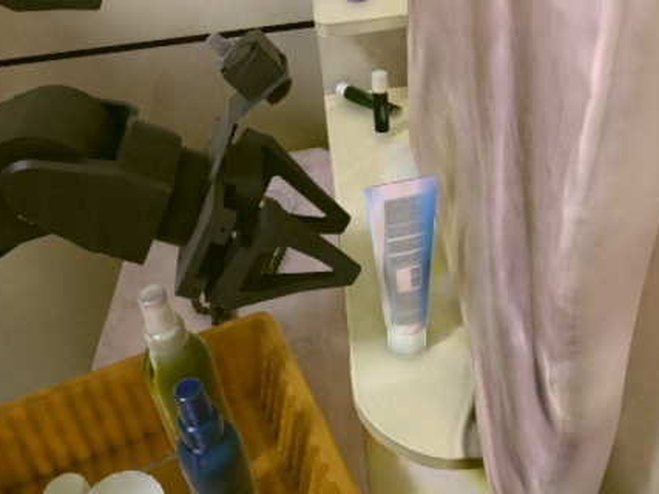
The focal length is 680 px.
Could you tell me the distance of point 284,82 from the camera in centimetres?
35.2

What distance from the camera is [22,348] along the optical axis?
1.349m

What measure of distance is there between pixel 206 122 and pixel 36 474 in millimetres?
633

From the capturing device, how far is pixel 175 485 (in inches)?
20.81

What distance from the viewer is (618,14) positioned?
0.185 meters

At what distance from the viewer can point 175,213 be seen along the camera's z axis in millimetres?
368

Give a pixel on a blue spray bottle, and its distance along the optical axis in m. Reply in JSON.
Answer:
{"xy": [209, 451], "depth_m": 0.421}

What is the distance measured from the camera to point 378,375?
0.468m

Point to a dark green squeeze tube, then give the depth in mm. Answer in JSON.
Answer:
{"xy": [355, 93], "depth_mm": 761}

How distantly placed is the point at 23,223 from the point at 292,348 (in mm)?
310

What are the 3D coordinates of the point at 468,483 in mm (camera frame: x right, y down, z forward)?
(103, 175, 507)

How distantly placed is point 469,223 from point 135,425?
1.059ft

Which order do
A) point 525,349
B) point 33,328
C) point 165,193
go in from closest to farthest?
point 525,349 < point 165,193 < point 33,328

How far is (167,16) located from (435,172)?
0.561m

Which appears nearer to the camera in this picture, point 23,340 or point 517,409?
point 517,409

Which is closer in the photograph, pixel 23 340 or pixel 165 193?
pixel 165 193

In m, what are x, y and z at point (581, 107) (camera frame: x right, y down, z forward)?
(0.077, -0.043, 0.211)

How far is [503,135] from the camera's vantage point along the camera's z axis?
0.295 m

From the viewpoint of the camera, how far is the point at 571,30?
213 millimetres
